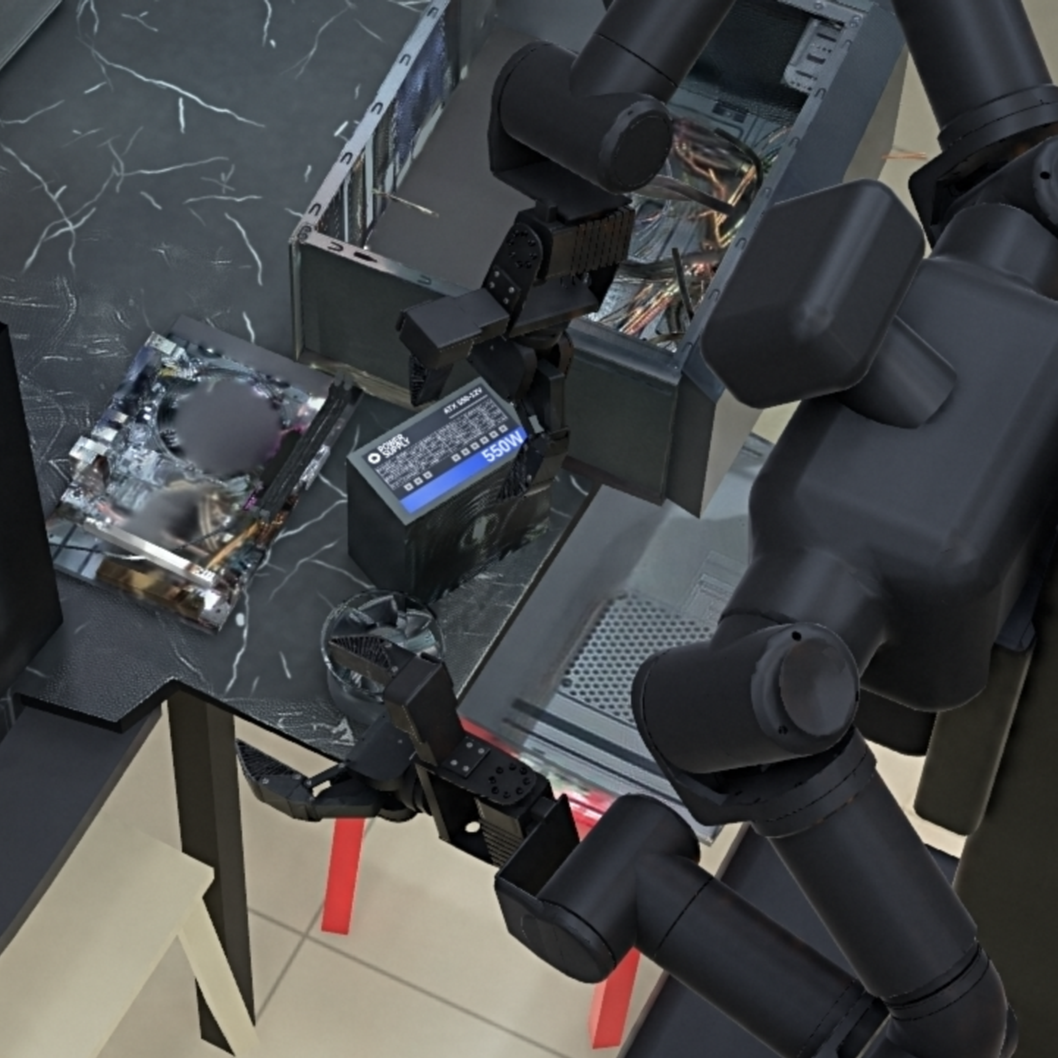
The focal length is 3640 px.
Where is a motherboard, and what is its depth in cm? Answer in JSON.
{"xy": [222, 461], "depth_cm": 301.0}
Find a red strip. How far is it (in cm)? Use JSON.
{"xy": [338, 910], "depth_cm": 366.5}
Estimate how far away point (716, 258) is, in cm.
310.0
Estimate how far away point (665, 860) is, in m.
2.539
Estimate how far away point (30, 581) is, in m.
2.845
